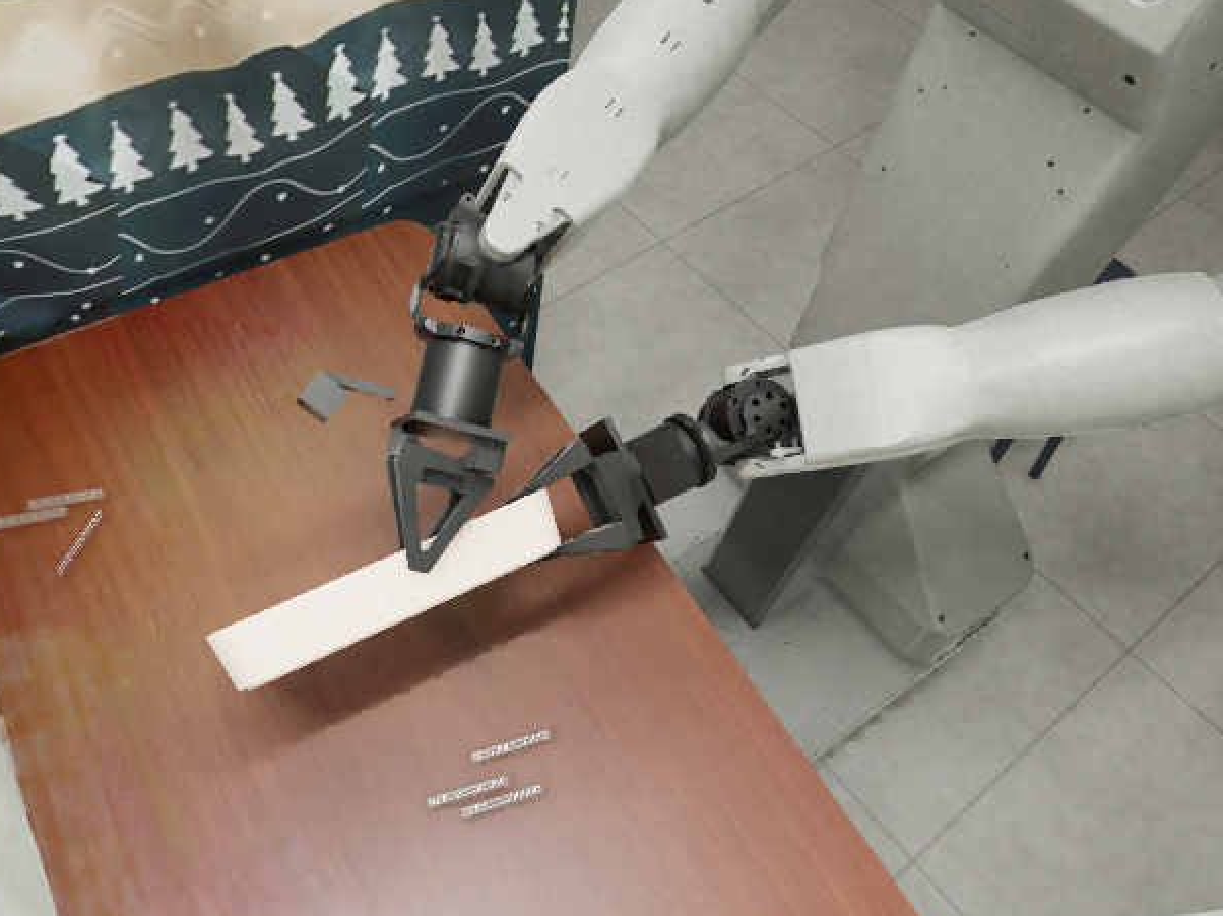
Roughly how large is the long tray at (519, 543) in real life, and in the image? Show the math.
Actual span ~ 24.5 cm
Opposite edges: (223, 665), (554, 520)
Apparent span = sqrt((554 - 223)**2 + (665 - 520)**2) = 361 px
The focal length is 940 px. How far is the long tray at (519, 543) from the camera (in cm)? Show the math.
Depth = focal length * actual span / apparent span = 940 * 24.5 / 361 = 63.8 cm
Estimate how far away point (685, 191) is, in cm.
228.9
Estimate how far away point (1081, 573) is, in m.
1.768
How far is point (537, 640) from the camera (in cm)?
86.4
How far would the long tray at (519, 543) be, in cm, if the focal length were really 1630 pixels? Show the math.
Depth = focal length * actual span / apparent span = 1630 * 24.5 / 361 = 110.6 cm
